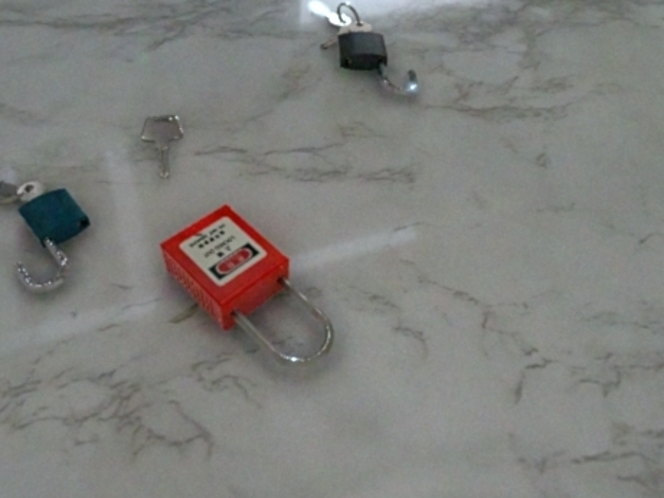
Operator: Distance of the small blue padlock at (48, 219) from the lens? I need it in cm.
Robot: 25.2 cm.
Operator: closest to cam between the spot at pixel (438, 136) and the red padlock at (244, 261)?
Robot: The red padlock at (244, 261).
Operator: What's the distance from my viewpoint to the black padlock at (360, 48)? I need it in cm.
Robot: 36.2 cm.
